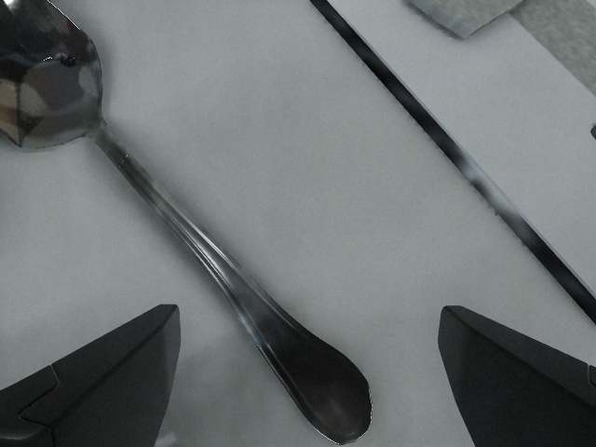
depth of the point at (348, 264)
Report lengths in cm. Number only.
16.5

In this picture, how far from the camera is the point at (453, 140) in cm? Number only.
18.1

The point at (60, 186) vs the point at (219, 398), which is nearer the lens?
point at (219, 398)

What's the z-distance of the metal spoon at pixel (59, 68) from the camera in cm? Number only.
18.8

camera distance: the point at (455, 365) less than the point at (103, 223)? Reply YES or NO.
YES

Could you estimate how far the point at (407, 260) is from the camera in cm? Number only.
16.6

